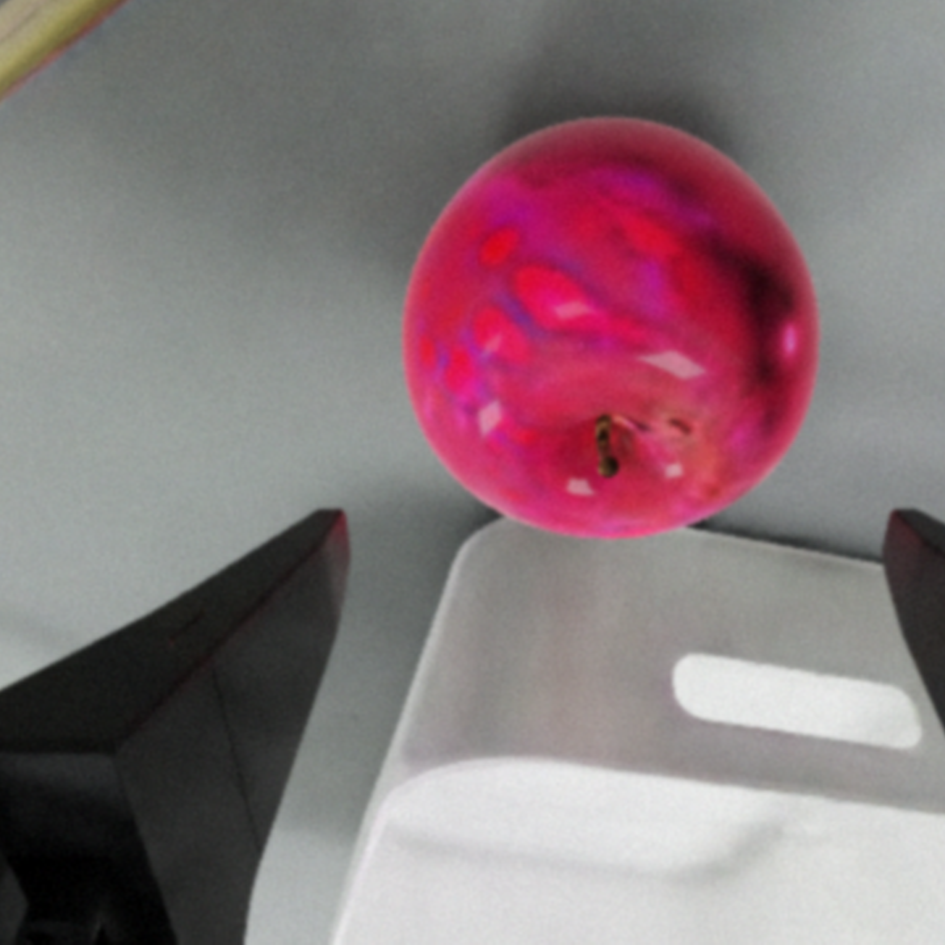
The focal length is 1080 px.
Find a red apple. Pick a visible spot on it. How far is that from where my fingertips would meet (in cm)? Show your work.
Where the fingertips would meet: pixel (616, 526), depth ≈ 17.2 cm
Red apple: pixel (657, 342), depth ≈ 17.7 cm
Forward = object depth − fingertip depth = 17.7 − 17.2 = 0.5 cm
Right of the fingertips ≈ 0.7 cm
Down from the fingertips ≈ -3.0 cm
Total distance = √(forward² + right² + down²) = √(0.5² + 0.7² + (-3.0)²) = 3.1 cm
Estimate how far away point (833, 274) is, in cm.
25.3
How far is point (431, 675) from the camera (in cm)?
29.7
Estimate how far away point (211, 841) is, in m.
0.12
